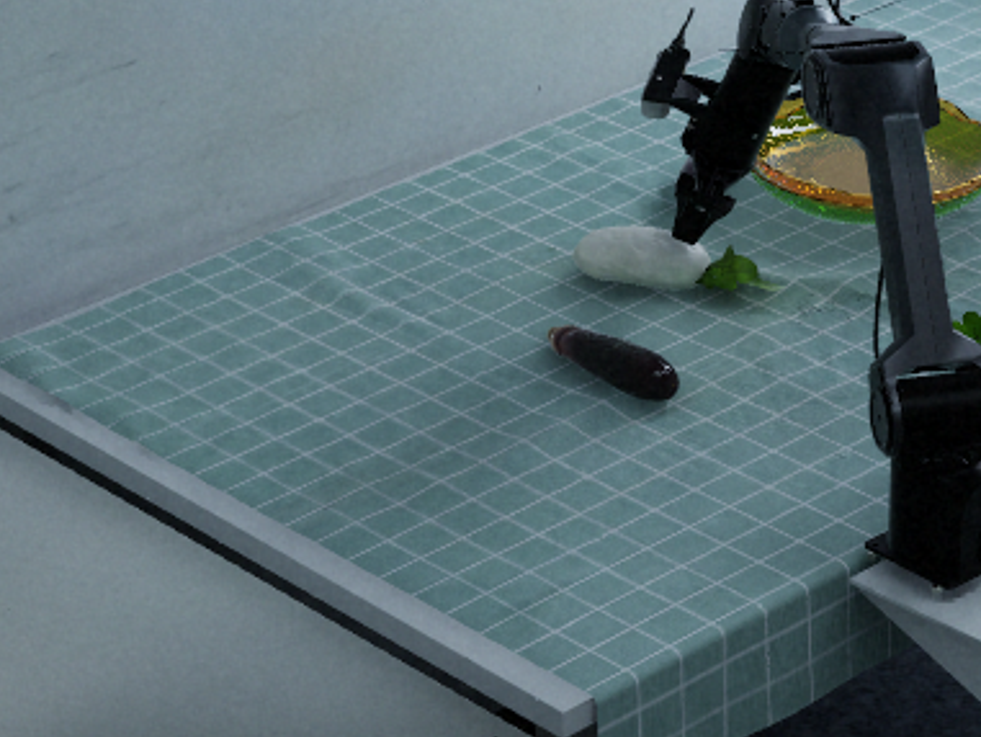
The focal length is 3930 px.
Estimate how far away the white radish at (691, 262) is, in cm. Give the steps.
Physical size ~ 17.2 cm
Opposite edges: (577, 246), (759, 272)
Size in pixels = sqrt((759 - 577)**2 + (272 - 246)**2) = 184 px
Distance = focal length * physical size / size in pixels = 3930 * 17.2 / 184 = 367.4 cm
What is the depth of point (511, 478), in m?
3.292
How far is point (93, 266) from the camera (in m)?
3.600
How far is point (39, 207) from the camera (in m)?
3.533
